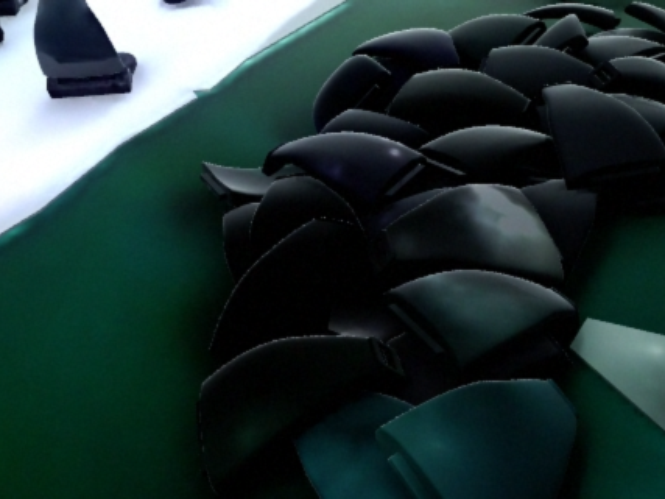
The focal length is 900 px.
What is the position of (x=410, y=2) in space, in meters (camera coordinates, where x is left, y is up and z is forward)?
(-0.048, 0.151, 0.550)

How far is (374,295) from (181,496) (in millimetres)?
96

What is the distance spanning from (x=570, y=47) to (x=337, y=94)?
10.5 centimetres

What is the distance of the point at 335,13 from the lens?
54.4 cm

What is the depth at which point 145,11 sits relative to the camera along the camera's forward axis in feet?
1.863

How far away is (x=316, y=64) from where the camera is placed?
48.2 centimetres

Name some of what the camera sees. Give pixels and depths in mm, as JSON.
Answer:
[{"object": "dark cover", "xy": [530, 438], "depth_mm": 228}]

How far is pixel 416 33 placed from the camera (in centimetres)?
41.9

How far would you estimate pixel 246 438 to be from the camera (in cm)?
23.8

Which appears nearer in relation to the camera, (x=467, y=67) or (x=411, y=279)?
(x=411, y=279)

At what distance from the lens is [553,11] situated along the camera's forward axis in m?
0.457

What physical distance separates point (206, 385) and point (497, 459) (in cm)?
9.0

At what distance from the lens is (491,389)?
0.766 ft

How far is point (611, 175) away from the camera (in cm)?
32.5

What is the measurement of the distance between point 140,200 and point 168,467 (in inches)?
6.01

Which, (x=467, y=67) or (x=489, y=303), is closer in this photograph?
(x=489, y=303)

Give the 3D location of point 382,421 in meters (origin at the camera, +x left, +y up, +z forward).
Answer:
(-0.013, -0.046, 0.238)

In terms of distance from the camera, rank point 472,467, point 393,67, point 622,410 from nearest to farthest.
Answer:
1. point 472,467
2. point 622,410
3. point 393,67
